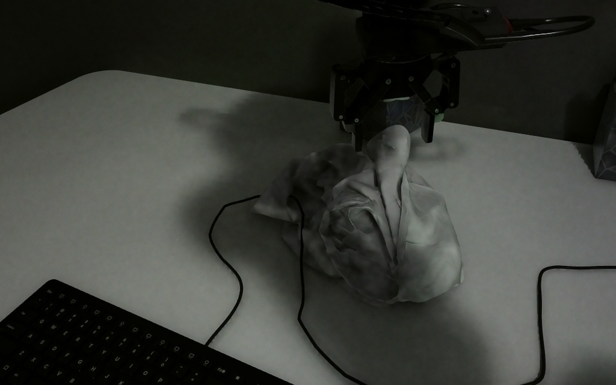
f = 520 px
**Question:** How much farther from the camera is the point at (168, 96) than the black cable at (303, 291)? Round it. Don't use digits.
**Answer:** fifty centimetres

**Question:** Judging by depth only, is the grey white towel at (404, 254) nearer to the viewer than the point at (7, 0)?
**Answer:** yes

**Question:** what is distance of the point at (213, 5) to the camera
Round it. Don't use digits.
**Answer:** one hundred eight centimetres

**Question:** Tell me how far into the scene the point at (518, 121) sits, measured from the camera. Round it. Don't use digits.
**Answer:** ninety-two centimetres

